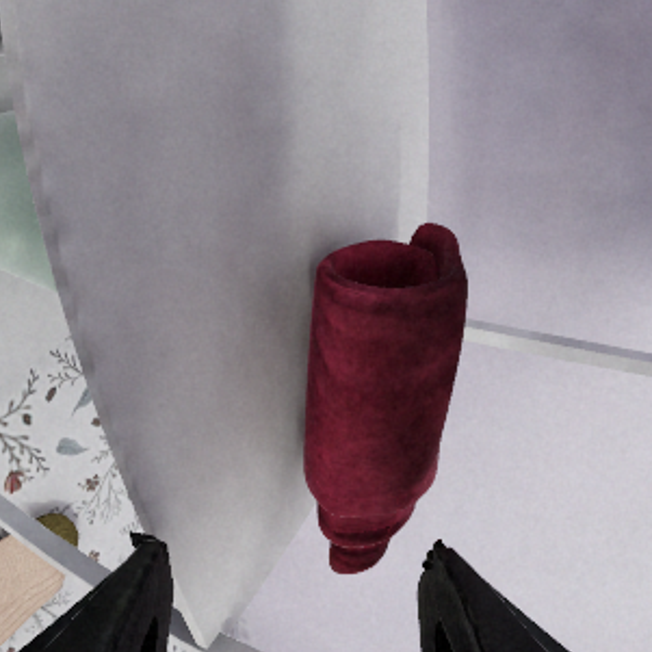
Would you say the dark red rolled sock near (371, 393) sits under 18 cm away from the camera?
Yes
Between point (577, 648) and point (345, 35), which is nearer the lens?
Point (345, 35)
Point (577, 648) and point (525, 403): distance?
31.9 cm
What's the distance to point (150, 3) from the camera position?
6.8 cm
